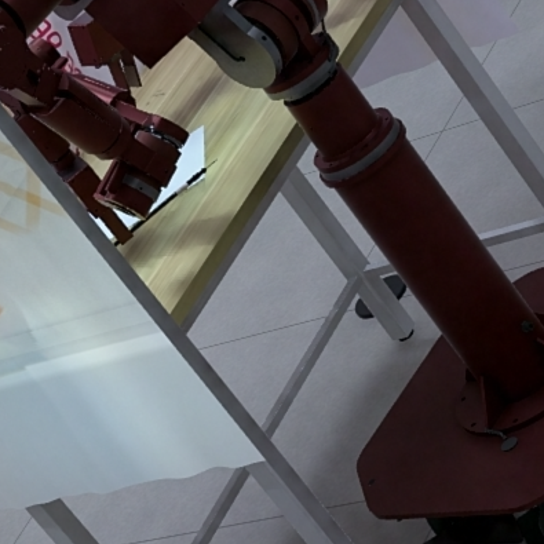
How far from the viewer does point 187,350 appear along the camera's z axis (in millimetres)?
3195

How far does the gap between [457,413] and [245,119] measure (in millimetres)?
567

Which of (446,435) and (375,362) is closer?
(446,435)

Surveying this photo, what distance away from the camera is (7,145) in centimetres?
320.1

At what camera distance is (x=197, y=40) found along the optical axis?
342.5 cm

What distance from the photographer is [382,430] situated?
386.1 centimetres

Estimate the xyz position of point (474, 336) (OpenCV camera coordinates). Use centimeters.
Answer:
(30.1, 9.6, 360.4)

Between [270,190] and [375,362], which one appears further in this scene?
[375,362]

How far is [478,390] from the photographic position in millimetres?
3755

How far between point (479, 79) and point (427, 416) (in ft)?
2.03

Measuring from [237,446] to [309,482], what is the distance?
3.213ft

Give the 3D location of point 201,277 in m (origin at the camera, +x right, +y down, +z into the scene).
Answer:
(-0.100, 0.008, 3.438)

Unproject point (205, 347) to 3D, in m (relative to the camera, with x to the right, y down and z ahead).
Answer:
(-0.140, 0.160, 5.101)

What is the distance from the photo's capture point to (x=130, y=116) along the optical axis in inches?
134.46

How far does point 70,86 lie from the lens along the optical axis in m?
3.21

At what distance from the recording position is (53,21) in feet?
13.54

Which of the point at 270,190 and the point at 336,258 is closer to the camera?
the point at 270,190

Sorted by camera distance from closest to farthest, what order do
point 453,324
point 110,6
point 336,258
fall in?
point 110,6
point 453,324
point 336,258

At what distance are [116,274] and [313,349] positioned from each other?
114.0 cm

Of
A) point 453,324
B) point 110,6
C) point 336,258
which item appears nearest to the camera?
point 110,6

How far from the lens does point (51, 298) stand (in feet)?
11.12

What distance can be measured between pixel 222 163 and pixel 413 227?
35.4cm

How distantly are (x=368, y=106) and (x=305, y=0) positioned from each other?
0.611 feet
